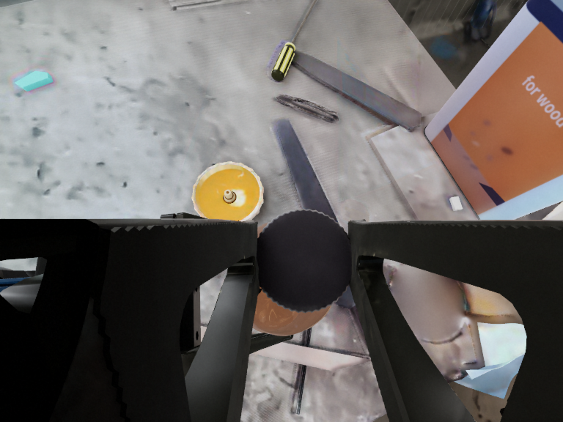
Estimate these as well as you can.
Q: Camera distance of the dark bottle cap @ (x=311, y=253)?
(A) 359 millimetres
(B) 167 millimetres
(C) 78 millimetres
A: C
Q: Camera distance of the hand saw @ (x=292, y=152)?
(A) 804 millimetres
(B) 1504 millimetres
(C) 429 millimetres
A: C
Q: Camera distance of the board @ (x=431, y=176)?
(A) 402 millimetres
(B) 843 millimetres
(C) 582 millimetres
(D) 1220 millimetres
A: A
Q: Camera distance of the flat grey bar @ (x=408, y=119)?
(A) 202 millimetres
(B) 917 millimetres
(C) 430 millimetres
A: C
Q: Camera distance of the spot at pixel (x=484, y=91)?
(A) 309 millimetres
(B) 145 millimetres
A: A
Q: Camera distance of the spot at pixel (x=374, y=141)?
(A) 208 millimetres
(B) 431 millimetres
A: B
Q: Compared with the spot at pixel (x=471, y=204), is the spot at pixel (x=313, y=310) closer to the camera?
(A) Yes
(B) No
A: A
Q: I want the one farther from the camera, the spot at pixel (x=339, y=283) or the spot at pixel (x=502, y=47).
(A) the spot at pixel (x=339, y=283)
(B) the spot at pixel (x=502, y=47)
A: B
